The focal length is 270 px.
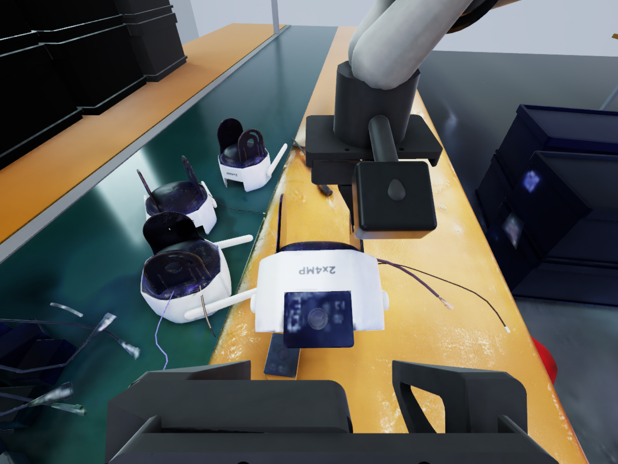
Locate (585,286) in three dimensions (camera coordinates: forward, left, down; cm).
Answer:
(112.3, -118.8, 23.2)

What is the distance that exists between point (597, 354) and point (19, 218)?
1.927m

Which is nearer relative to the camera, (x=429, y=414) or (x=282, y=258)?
(x=282, y=258)

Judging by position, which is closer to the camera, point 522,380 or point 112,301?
point 522,380

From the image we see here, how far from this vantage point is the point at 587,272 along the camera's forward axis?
104.7 cm

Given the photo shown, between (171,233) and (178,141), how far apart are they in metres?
0.561

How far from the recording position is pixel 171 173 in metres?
0.718

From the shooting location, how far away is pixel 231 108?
1041 mm

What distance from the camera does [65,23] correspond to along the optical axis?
84.8cm

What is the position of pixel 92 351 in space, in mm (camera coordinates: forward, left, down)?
(391, 311, 171)

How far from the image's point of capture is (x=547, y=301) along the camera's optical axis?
1.209m

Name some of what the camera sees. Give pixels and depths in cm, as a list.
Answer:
- black module (315,311): 20.6 cm

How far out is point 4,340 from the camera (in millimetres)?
374

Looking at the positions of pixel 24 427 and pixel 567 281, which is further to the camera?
pixel 567 281

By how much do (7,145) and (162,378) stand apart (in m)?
1.047

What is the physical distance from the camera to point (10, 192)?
653 mm

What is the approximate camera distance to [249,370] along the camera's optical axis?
0.520 ft

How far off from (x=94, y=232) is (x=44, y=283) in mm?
126
